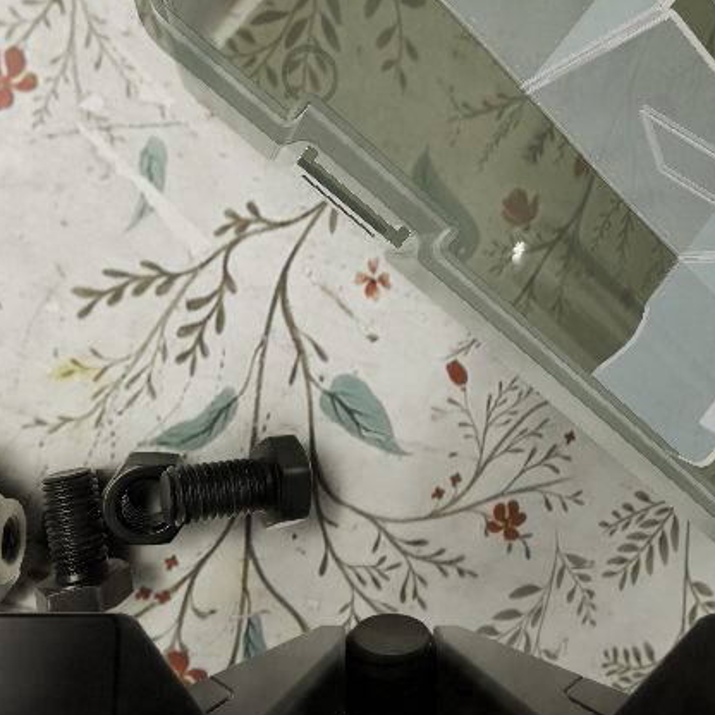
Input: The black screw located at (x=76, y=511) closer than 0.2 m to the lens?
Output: Yes
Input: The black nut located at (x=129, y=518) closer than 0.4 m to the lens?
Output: Yes
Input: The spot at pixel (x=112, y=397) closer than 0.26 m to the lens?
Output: Yes
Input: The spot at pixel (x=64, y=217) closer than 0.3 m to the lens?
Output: Yes
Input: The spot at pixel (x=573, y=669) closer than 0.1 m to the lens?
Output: No
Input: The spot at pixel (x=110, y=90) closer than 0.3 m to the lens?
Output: Yes
